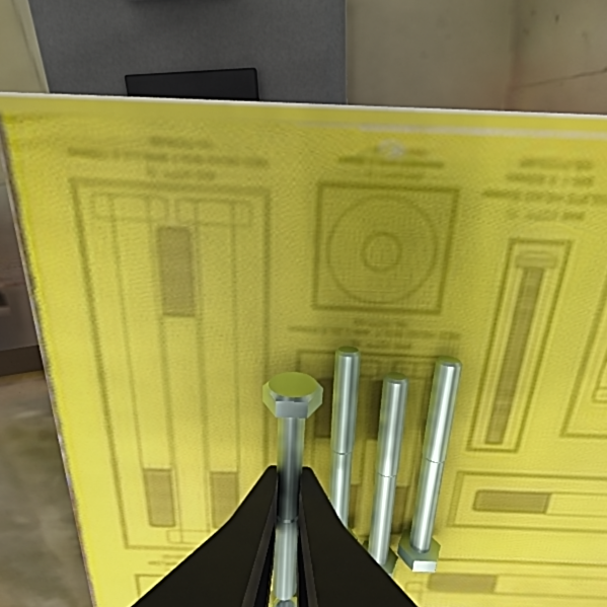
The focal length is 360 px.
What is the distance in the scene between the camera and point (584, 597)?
13.6 cm

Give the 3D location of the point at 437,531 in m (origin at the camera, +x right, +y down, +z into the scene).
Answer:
(0.049, 0.085, 0.128)

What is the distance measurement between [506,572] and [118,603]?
0.155m

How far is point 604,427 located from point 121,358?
159mm

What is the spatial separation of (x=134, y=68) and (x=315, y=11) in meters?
0.280

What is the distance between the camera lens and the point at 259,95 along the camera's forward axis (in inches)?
22.15

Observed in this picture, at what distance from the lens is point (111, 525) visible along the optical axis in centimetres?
13.0

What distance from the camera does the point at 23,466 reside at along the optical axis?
135 mm

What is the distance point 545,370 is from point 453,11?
2.805 ft

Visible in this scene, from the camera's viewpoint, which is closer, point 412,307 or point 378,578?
point 378,578

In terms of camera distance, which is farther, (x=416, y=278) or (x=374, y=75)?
(x=374, y=75)

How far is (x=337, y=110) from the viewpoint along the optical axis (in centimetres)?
9.3

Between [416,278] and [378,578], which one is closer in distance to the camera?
[378,578]

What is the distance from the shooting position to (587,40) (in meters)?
0.718

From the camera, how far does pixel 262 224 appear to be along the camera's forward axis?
0.331ft

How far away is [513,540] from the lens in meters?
0.129

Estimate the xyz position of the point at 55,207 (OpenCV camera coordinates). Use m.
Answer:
(-0.069, -0.026, 0.100)
